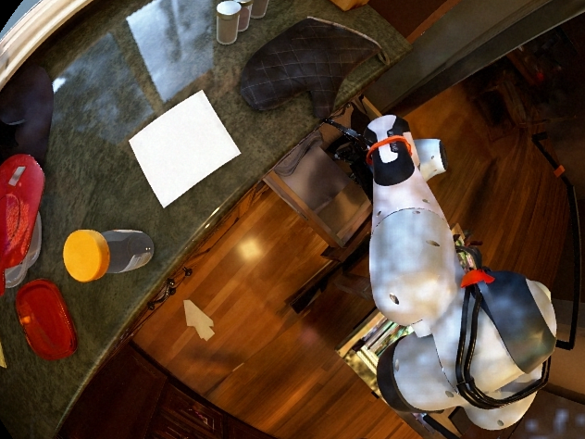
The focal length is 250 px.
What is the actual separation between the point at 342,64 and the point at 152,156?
16.43 inches

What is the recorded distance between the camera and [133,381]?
2.671 ft

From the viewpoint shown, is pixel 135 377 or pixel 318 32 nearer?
pixel 318 32

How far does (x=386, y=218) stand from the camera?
28.5cm

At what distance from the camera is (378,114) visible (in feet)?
2.554

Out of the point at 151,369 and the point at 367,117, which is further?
the point at 151,369

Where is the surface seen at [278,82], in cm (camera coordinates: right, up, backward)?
(-2.9, 24.5, -40.9)

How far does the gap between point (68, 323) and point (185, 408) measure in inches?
39.12

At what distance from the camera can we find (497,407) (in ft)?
0.410

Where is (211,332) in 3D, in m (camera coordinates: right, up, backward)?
(-0.444, -0.597, -1.220)

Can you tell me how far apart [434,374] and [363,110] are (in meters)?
0.835

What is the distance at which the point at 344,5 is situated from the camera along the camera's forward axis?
463mm

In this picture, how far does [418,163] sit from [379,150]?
0.500 ft

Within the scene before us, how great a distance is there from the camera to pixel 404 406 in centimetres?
20.1

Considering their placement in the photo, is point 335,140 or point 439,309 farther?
point 335,140

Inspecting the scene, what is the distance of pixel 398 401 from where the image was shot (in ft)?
0.676

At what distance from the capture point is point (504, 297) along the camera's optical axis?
14.9cm
